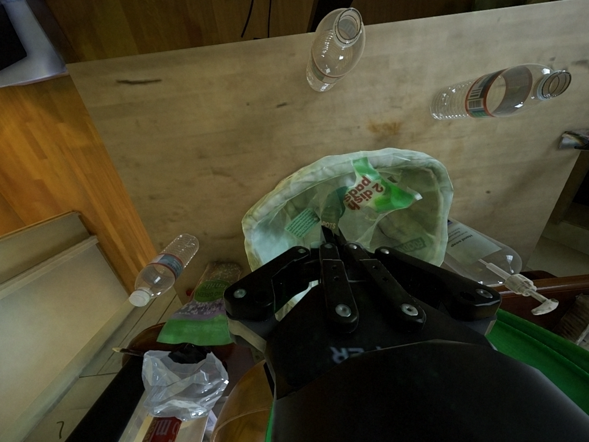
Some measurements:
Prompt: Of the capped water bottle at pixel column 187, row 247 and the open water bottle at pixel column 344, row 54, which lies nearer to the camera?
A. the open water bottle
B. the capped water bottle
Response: A.

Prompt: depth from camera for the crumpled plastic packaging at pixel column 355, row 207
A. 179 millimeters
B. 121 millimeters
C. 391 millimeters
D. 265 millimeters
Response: A.

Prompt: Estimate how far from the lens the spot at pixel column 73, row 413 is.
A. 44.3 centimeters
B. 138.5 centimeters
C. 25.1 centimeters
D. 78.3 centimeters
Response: A.

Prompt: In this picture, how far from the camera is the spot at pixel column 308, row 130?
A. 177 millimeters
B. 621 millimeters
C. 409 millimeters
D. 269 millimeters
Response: C.

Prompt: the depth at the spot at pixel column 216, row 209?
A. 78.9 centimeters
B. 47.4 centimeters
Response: B.

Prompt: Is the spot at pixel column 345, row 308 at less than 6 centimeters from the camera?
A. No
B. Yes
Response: A.

